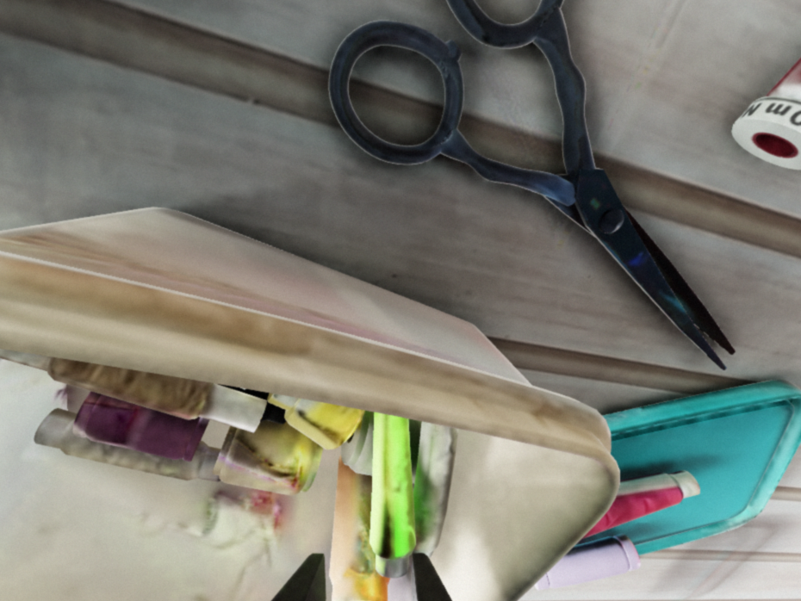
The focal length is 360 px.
the spot at pixel x=80, y=467 horizontal side vs hand: left
fingertip plane to the lime green thread spool at x=392, y=496: 0.9 cm
fingertip distance (the spot at pixel x=672, y=299): 11.0 cm
jaw alignment to the lime green thread spool at x=392, y=496: right 0.5 cm, then up 1.3 cm
wrist frame vert delta from the gripper axis to the spot at pixel x=80, y=467: up 0.9 cm
